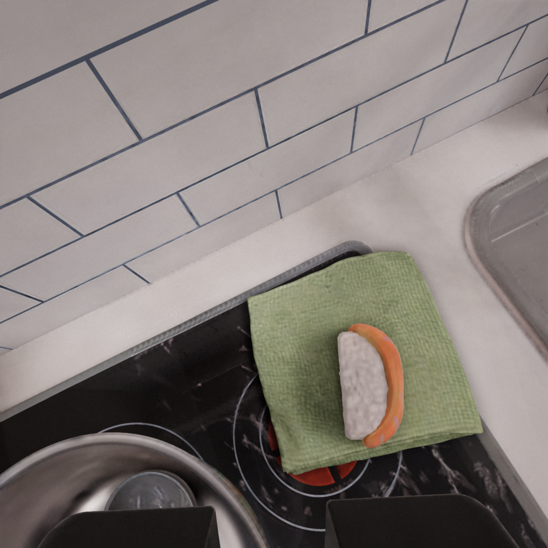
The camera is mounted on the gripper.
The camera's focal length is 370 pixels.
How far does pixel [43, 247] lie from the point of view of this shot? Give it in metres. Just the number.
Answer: 0.172
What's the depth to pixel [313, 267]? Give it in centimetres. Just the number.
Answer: 23.2
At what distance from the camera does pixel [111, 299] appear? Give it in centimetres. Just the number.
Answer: 24.4
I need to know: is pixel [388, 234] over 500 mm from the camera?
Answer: no
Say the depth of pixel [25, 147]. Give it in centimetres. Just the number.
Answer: 12.6
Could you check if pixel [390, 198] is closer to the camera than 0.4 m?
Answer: yes
